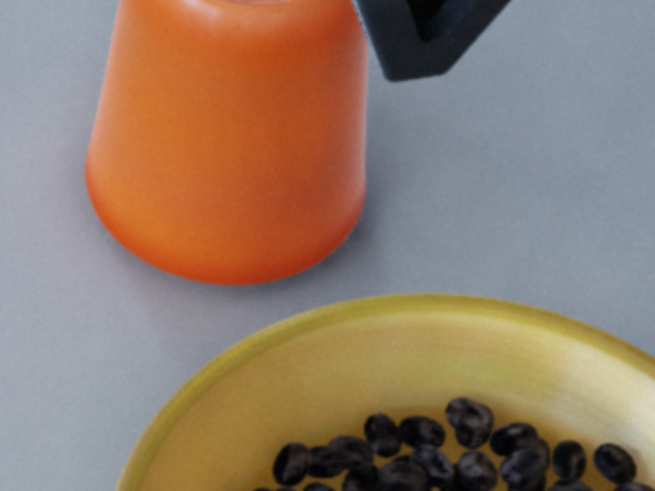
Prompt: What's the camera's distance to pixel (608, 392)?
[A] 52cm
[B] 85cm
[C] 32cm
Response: B

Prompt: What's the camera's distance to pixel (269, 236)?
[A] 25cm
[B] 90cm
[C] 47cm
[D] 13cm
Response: B

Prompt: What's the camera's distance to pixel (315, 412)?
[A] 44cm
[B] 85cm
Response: B

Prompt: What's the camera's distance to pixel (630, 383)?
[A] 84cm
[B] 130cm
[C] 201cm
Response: A

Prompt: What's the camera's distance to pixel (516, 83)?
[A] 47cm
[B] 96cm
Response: B

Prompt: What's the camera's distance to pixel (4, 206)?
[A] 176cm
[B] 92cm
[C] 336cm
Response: B

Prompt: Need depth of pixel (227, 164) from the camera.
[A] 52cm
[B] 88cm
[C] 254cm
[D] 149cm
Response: B

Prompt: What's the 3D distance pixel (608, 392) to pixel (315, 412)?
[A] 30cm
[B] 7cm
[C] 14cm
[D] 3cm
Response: B

